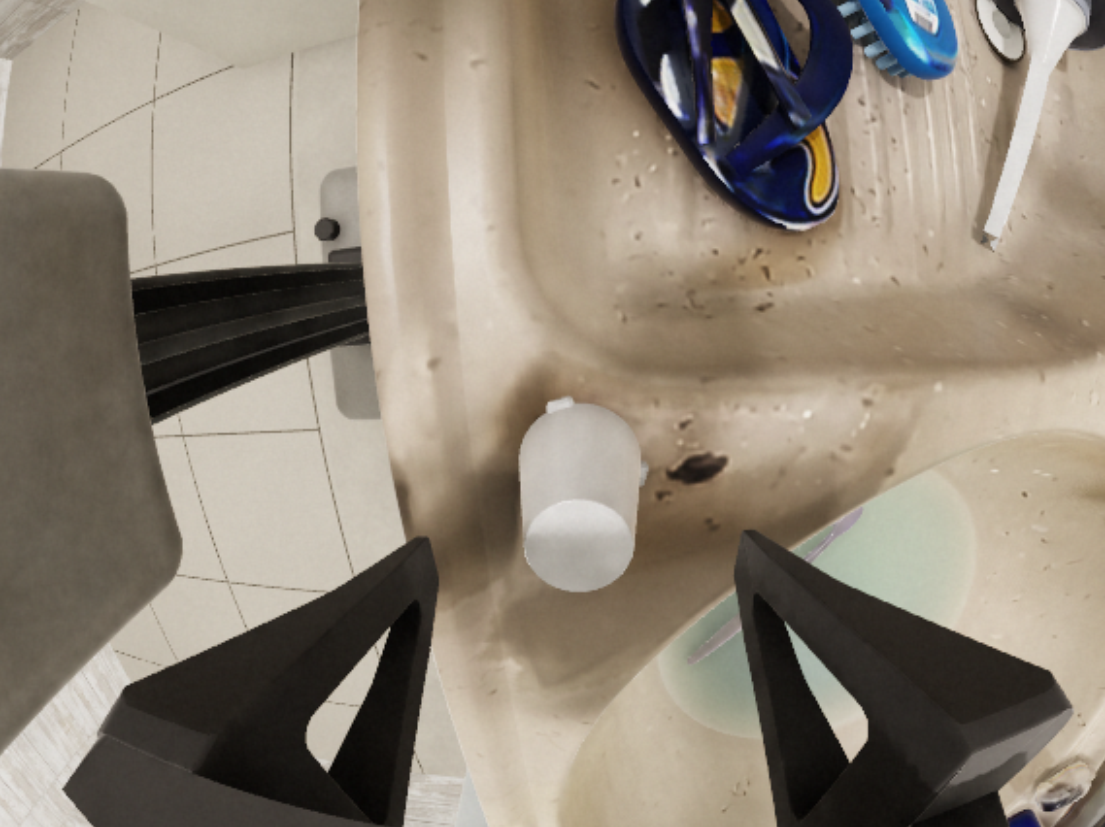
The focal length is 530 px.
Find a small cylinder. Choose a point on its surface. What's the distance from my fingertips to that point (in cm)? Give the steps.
Where the fingertips would meet: pixel (585, 557), depth ≈ 11.4 cm
Small cylinder: pixel (577, 449), depth ≈ 12.8 cm
Forward = object depth − fingertip depth = 12.8 − 11.4 = 1.4 cm
Right of the fingertips ≈ -0.2 cm
Down from the fingertips ≈ -2.4 cm
Total distance = √(forward² + right² + down²) = √(1.4² + (-0.2)² + (-2.4)²) = 2.8 cm
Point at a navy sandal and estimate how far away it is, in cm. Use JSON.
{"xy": [735, 78], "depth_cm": 16.4}
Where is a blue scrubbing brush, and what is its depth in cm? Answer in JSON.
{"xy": [902, 26], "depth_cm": 14.7}
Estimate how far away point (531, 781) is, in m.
0.21
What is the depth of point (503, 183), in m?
0.14
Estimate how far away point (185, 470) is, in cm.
116.8
